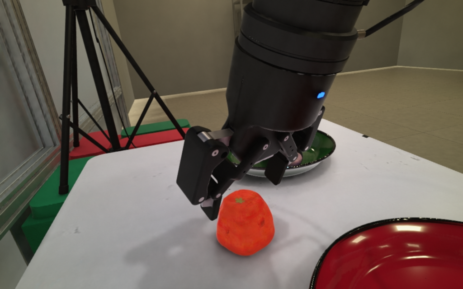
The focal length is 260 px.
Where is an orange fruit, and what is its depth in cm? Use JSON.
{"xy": [252, 234], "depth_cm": 27.3}
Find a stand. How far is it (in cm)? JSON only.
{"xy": [72, 72], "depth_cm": 77.2}
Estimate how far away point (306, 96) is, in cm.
16.6
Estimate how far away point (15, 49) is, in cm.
74.5
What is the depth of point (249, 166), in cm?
21.4
